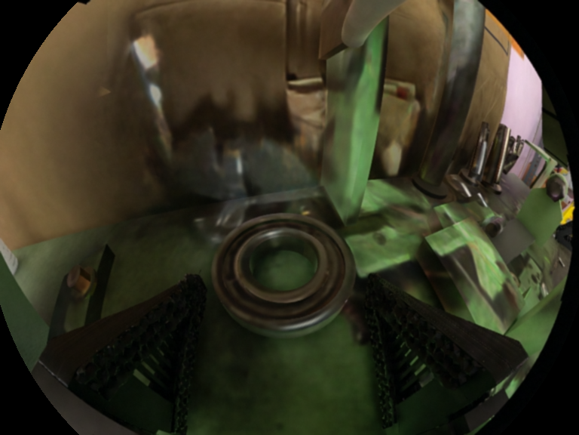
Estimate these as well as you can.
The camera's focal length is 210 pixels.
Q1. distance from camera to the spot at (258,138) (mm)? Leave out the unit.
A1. 161

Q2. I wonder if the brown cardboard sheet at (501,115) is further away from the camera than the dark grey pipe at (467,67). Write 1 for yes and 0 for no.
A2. 1

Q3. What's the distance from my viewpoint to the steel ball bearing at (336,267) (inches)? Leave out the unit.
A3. 4.4

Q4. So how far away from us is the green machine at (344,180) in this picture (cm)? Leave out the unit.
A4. 14.3

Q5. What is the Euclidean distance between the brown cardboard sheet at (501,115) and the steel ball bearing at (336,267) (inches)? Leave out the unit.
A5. 16.7

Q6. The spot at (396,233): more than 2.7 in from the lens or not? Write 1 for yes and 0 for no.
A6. 1

